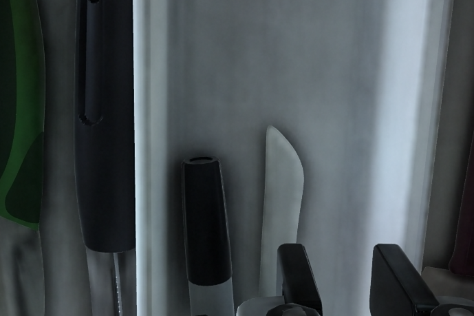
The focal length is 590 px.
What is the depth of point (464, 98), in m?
0.244
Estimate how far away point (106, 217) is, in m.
0.226
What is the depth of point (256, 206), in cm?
25.2
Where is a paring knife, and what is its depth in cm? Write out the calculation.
Location: (289, 166)
Opposite edges: (263, 211), (299, 212)
Size in the image = √((299 − 263)² + (212 − 211)²) = 36 px
Actual size ≈ 1.5 cm
Distance = focal length × actual size ÷ size in the image = 590 × 1.5 ÷ 36 = 24.6 cm
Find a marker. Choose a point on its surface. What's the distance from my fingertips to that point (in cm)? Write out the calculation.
Where the fingertips would meet: at (335, 277), depth ≈ 16.8 cm
Marker: at (203, 259), depth ≈ 23.8 cm
Ahead = object depth − fingertip depth = 23.8 − 16.8 = 7.0 cm
Right of the fingertips ≈ -4.2 cm
Down from the fingertips ≈ 0.6 cm
Distance = √(ahead² + right² + down²) = √(7.0² + (-4.2)² + 0.6²) = 8.2 cm
